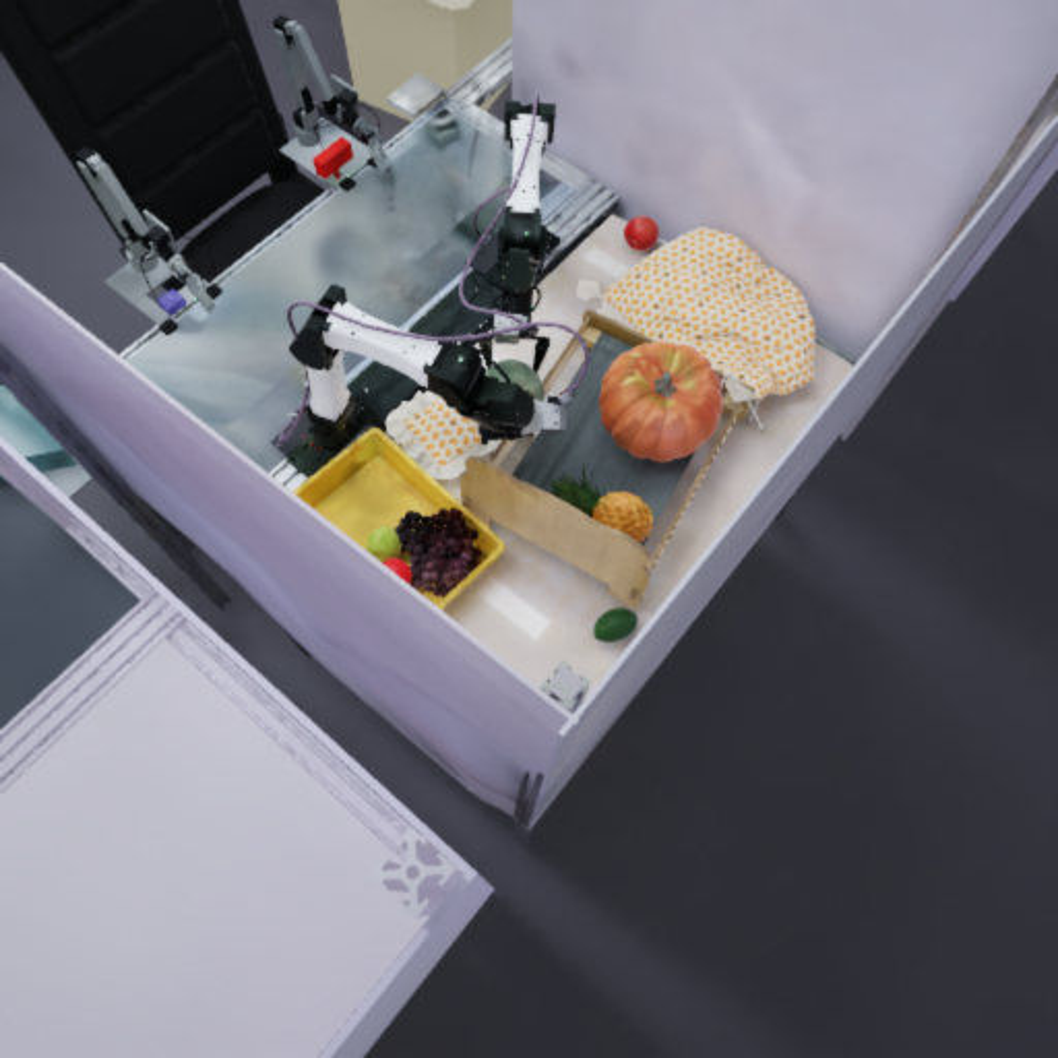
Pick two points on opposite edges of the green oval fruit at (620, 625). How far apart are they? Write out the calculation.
Real size ≈ 8.0 cm
Edges: (595, 625), (638, 625)
Apparent size = 638 - 595 = 43 px
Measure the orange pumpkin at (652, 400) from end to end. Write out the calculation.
Real size ≈ 23.0 cm
Edges: (599, 400), (722, 400)
Apparent size = 722 - 599 = 123 px
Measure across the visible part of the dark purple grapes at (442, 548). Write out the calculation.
Real size ≈ 13.6 cm
Edges: (409, 559), (476, 538)
Apparent size = √((476 - 409)² + (559 - 538)²) = 70 px
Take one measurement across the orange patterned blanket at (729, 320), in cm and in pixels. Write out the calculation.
Real size ≈ 45.9 cm
Edges: (644, 258), (811, 381)
Apparent size = √((811 - 644)² + (381 - 258)²) = 207 px
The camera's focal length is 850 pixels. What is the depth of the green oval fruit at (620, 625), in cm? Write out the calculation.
Depth = focal length · real size / apparent size = 850 · 8.0 / 43 = 158.1 cm
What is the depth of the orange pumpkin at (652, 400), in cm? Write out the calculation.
Depth = focal length · real size / apparent size = 850 · 23.0 / 123 = 158.9 cm
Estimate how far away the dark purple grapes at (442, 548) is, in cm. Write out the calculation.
Depth = focal length · real size / apparent size = 850 · 13.6 / 70 = 165.1 cm
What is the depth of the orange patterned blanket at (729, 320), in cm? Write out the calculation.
Depth = focal length · real size / apparent size = 850 · 45.9 / 207 = 188.5 cm
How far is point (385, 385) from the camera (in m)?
1.80
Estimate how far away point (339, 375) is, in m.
1.48
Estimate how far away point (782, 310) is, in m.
1.80
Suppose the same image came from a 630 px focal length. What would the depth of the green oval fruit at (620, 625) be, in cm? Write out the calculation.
Depth = focal length · real size / apparent size = 630 · 8.0 / 43 = 117.2 cm
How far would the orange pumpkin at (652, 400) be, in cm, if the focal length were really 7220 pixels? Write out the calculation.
Depth = focal length · real size / apparent size = 7220 · 23.0 / 123 = 1350.1 cm
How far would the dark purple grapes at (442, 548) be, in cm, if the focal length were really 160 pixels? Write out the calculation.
Depth = focal length · real size / apparent size = 160 · 13.6 / 70 = 31.1 cm
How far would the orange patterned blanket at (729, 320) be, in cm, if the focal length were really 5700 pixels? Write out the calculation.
Depth = focal length · real size / apparent size = 5700 · 45.9 / 207 = 1263.9 cm
